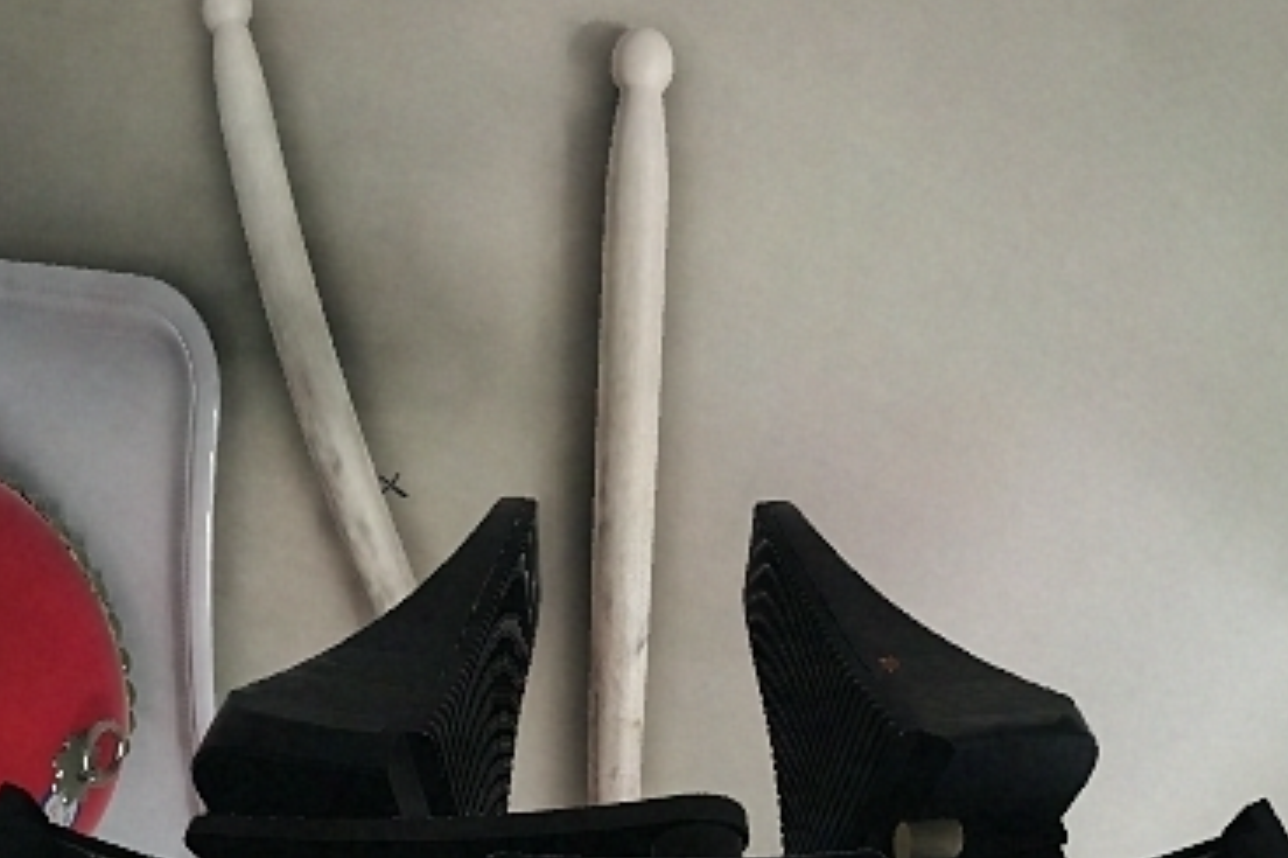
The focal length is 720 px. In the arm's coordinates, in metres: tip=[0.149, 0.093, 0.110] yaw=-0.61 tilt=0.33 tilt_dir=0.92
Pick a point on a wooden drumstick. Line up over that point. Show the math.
Wooden drumstick: at (614, 639)
Where the gripper would land: (638, 496)
Gap right in the picture: about -0.004 m
Gap up in the picture: about -0.036 m
Picture right, in the arm's axes = (cos(yaw), sin(yaw)) = (cos(-0.61), sin(-0.61)) = (0.820, -0.573)
Picture up, in the arm's axes = (-sin(yaw), cos(yaw)) = (0.573, 0.820)
Move = gap right * picture right + gap up * picture up = -0.004 * (0.820, -0.573) + (-0.036) * (0.573, 0.820) = (-0.024, -0.027) m
New position = tip + move = (0.149, 0.093) + (-0.024, -0.027) = (0.125, 0.066) m
Length of the move = sqrt((-0.024)^2 + (-0.027)^2) = 0.036 m
Lined up before moving (within 0.02 m)? 0.036 >= 0.02, so no
